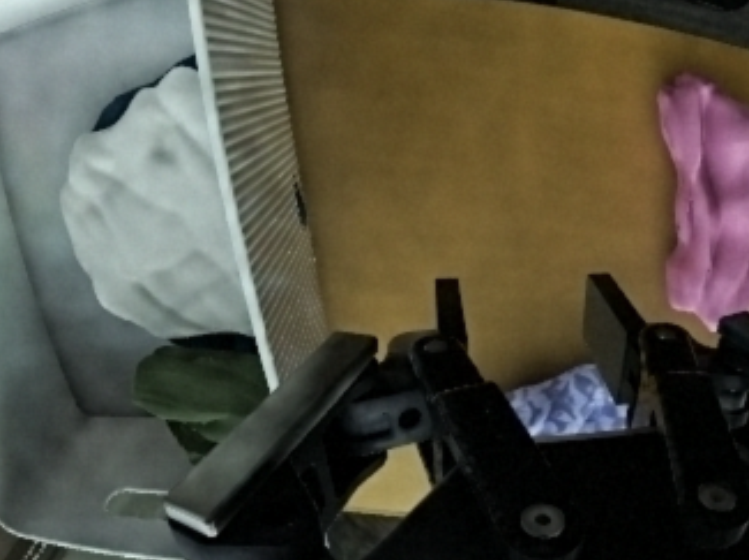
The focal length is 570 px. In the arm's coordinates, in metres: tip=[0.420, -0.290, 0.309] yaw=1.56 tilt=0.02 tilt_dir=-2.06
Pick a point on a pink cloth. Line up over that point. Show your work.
Pink cloth: pixel (734, 229)
Spot straight below the gripper: (472, 159)
Offset right in the picture: about 0.171 m
Offset up in the picture: about -0.034 m
Picture right, in the arm's axes = (cos(yaw), sin(yaw)) = (cos(1.56), sin(1.56)) = (0.011, 1.000)
Picture up, in the arm's axes = (-sin(yaw), cos(yaw)) = (-1.000, 0.011)
Move = offset right * picture right + offset up * picture up = 0.171 * (0.011, 1.000) + (-0.034) * (-1.000, 0.011) = (0.036, 0.171) m
New position = tip + move = (0.420, -0.290) + (0.036, 0.171) = (0.456, -0.119) m
Length of the move = sqrt(0.036^2 + 0.171^2) = 0.175 m
Lined up before moving (within 0.02 m)? 0.175 >= 0.02, so no
